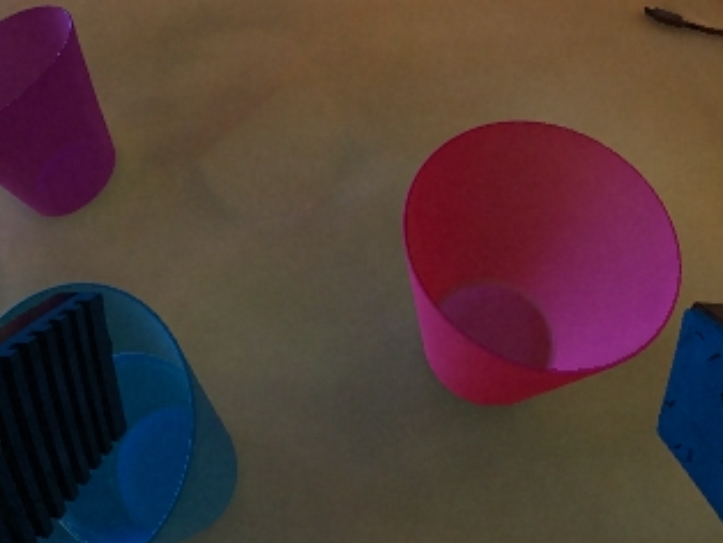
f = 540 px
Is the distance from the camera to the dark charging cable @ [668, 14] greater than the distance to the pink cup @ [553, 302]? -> Yes
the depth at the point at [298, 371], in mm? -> That's 202 millimeters.
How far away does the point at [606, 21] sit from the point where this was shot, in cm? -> About 30.1 centimeters.
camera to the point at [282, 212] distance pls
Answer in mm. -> It's roughly 235 millimeters from the lens.
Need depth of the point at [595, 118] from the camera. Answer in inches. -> I'd estimate 10.2 inches.
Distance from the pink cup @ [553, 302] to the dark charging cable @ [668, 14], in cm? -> Approximately 25.3 centimeters.
